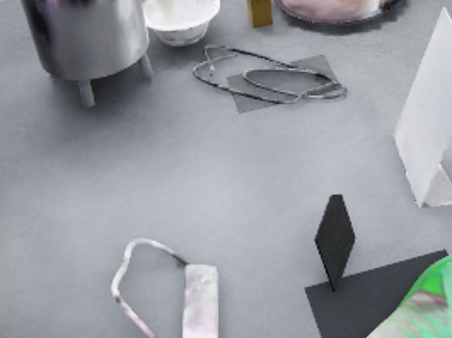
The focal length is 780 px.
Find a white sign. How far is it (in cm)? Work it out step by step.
Position in the image: (423, 152)
Edge pixels: (422, 208), (448, 17)
Apparent size = sqrt((448 - 422)^2 + (208 - 17)^2) = 193 px
Physical size ≈ 30.2 cm
Depth = focal length * physical size / apparent size = 780 * 30.2 / 193 = 122.1 cm
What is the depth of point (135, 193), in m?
1.335
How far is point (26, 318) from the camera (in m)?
1.154
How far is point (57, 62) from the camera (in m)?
1.475
